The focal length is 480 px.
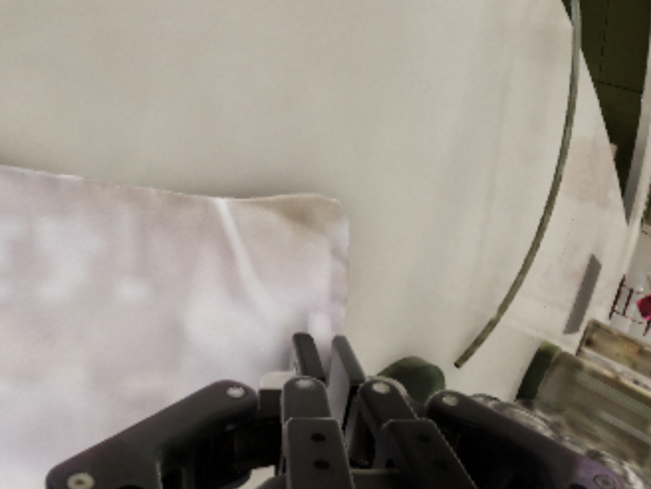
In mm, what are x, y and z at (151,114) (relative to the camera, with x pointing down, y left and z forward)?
(-36, 45, 119)

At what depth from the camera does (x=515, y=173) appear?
340 millimetres

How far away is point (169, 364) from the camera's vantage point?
5.42 inches

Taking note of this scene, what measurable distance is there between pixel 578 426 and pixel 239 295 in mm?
586

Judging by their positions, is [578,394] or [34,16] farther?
[578,394]

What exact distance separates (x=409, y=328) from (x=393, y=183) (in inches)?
3.79

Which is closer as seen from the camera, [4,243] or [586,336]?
[4,243]

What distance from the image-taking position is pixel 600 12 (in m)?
1.46

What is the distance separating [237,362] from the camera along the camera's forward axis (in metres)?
0.15

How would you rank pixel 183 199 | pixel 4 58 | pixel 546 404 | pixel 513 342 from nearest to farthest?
pixel 4 58
pixel 183 199
pixel 513 342
pixel 546 404

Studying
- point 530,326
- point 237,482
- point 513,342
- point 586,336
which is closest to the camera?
point 237,482

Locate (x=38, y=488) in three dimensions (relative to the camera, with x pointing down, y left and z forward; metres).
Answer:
(0.075, 0.088, 0.115)

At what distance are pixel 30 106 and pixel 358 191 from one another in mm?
132

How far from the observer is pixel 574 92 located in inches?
12.65

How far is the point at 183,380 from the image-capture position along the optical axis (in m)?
0.14

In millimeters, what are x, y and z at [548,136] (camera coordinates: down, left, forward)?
(-99, -198, 388)

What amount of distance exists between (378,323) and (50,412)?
167mm

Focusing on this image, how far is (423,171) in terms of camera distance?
0.23 metres

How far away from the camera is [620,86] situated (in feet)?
4.65

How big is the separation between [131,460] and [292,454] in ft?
0.10

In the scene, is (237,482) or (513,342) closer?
(237,482)

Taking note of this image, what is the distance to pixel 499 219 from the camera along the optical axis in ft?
1.11

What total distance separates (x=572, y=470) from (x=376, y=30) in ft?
0.54
